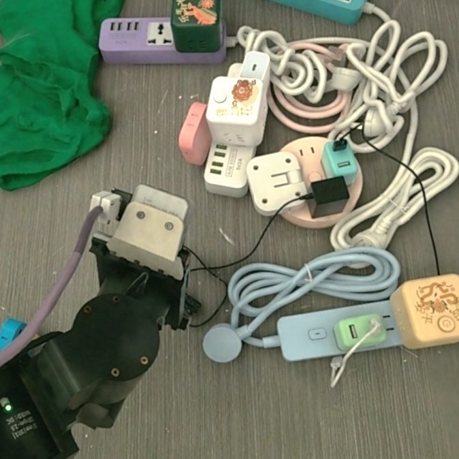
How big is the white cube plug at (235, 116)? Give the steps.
Physical span: about 7.5 cm
Edge pixels: (233, 144), (239, 77)
Span in pixels = sqrt((239 - 233)^2 + (144 - 77)^2) = 67 px
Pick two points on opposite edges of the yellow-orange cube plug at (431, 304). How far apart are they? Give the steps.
Physical span: about 6.4 cm
Edge pixels: (424, 278), (443, 344)
Span in pixels = sqrt((443 - 424)^2 + (344 - 278)^2) = 69 px
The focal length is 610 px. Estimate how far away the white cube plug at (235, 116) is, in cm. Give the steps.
Depth = focal length * physical span / span in pixels = 610 * 7.5 / 67 = 68.3 cm
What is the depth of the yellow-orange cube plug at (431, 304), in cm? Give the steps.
Depth = focal length * physical span / span in pixels = 610 * 6.4 / 69 = 56.6 cm
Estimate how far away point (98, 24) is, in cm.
80.9
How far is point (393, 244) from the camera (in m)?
0.67
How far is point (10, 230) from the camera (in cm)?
73.8
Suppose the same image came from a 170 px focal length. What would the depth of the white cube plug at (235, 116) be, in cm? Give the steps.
Depth = focal length * physical span / span in pixels = 170 * 7.5 / 67 = 19.0 cm
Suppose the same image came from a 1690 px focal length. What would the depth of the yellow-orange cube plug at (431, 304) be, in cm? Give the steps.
Depth = focal length * physical span / span in pixels = 1690 * 6.4 / 69 = 156.8 cm
